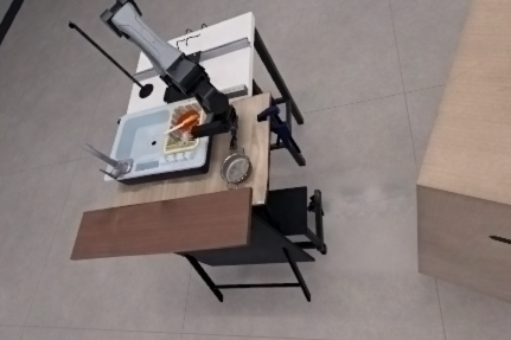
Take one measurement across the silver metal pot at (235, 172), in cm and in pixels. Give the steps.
Real size ≈ 9.7 cm
Edges: (221, 175), (250, 161)
Size in the image = √((250 − 221)² + (175 − 161)²) = 32 px
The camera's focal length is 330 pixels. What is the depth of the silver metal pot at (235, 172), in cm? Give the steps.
Distance = focal length × real size ÷ size in the image = 330 × 9.7 ÷ 32 = 100.0 cm
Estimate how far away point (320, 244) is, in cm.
146.4
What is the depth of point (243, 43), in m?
1.217
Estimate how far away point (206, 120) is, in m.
0.918
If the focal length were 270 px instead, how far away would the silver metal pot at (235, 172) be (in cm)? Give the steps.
Distance = focal length × real size ÷ size in the image = 270 × 9.7 ÷ 32 = 81.8 cm
